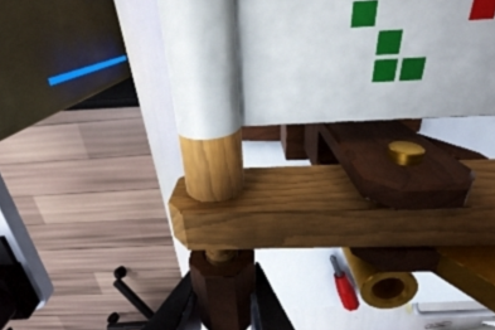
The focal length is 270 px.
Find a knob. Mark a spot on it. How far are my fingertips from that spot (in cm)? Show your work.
Where the fingertips would meet: pixel (229, 274), depth ≈ 10.2 cm
Knob: pixel (229, 286), depth ≈ 7.8 cm
Forward = object depth - fingertip depth = 7.8 - 10.2 = -2.4 cm
Right of the fingertips ≈ 0.1 cm
Down from the fingertips ≈ -0.8 cm
Total distance = √(forward² + right² + down²) = √((-2.4)² + 0.1² + (-0.8)²) = 2.5 cm
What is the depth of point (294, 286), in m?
0.233
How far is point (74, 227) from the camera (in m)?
1.277
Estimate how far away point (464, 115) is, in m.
0.065
